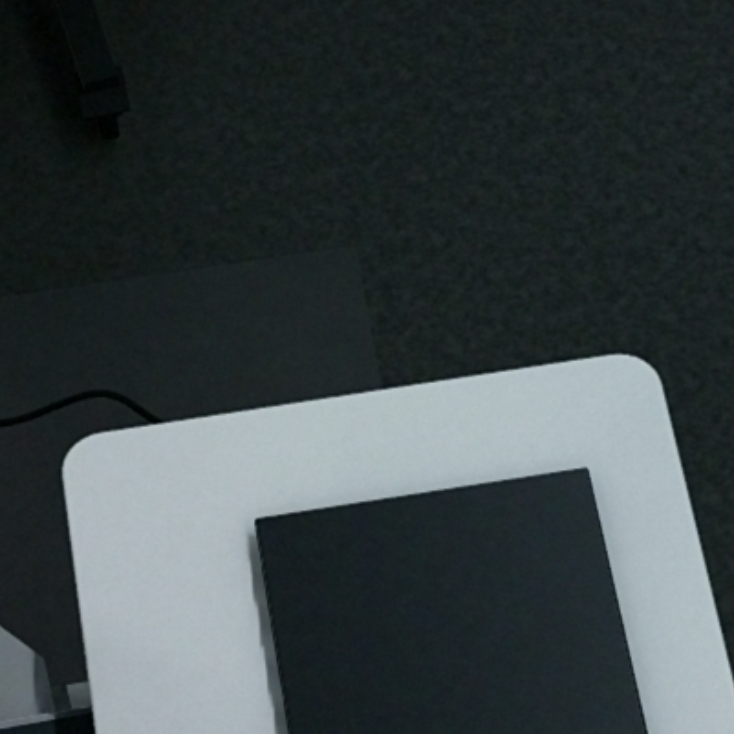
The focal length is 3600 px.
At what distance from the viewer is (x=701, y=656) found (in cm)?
237.5

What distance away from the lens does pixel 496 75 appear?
3701 millimetres

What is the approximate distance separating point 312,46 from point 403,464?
4.360ft

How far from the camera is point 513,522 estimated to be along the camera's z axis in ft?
7.928

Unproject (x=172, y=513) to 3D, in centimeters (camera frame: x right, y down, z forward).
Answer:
(-13.3, 10.0, 245.5)

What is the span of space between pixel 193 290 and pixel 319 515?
45.58 inches

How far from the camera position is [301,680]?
7.729 ft

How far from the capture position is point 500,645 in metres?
2.364

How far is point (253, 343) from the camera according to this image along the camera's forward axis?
3522mm

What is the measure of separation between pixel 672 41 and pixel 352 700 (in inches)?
59.60

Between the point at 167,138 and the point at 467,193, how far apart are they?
12.43 inches

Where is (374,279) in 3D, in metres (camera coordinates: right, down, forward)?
(0.007, -0.087, 3.562)

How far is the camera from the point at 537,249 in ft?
11.724

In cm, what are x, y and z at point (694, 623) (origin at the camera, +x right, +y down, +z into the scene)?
(21.8, 17.0, 239.0)

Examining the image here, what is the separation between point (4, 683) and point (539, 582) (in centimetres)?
38.3

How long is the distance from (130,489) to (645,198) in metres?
1.245

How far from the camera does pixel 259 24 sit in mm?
3754

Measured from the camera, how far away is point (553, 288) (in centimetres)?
354.6
